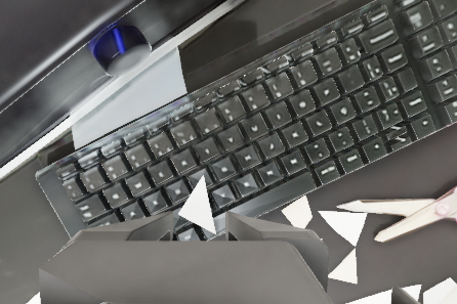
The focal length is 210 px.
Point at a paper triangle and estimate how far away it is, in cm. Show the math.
Pixel: (201, 213)
Edge pixels: (180, 210), (209, 204)
Apparent size = √((209 - 180)² + (210 - 204)²) = 30 px
True size ≈ 2.1 cm
Depth = focal length · true size / apparent size = 210 · 2.1 / 30 = 14.7 cm
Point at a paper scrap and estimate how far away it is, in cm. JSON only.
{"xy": [350, 226], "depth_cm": 16.4}
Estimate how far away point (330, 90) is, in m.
0.143
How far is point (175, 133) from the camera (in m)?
0.145
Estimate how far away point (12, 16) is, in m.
0.101
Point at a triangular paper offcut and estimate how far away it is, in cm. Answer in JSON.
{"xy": [345, 266], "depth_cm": 16.5}
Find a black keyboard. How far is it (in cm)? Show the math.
Pixel: (151, 167)
Edge pixels: (264, 56), (328, 183)
Apparent size = √((328 - 264)² + (183 - 56)²) = 142 px
True size ≈ 10.1 cm
Depth = focal length · true size / apparent size = 210 · 10.1 / 142 = 14.9 cm
